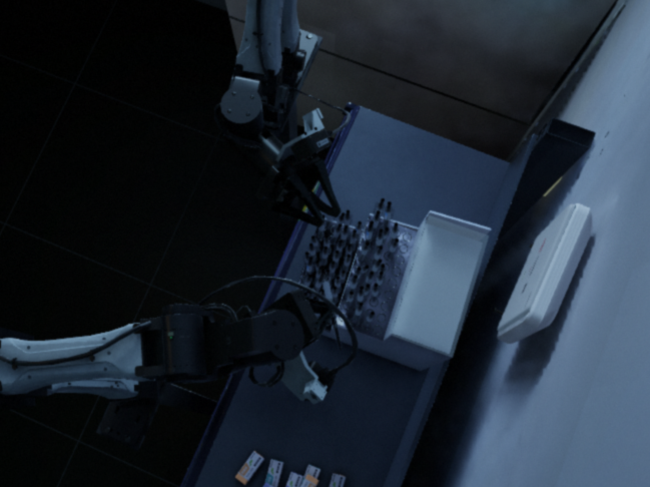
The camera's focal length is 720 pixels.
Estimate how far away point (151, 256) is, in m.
2.60
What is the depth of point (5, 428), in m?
2.53
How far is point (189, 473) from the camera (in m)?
1.23
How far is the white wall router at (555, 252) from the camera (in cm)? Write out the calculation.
Real span ~ 19.1 cm
Edge pixels: (518, 340), (577, 203)
Span in pixels = sqrt((577 - 518)**2 + (340 - 203)**2) = 149 px
Distance from the camera = focal length * real span / span in pixels = 720 * 19.1 / 149 = 92.3 cm
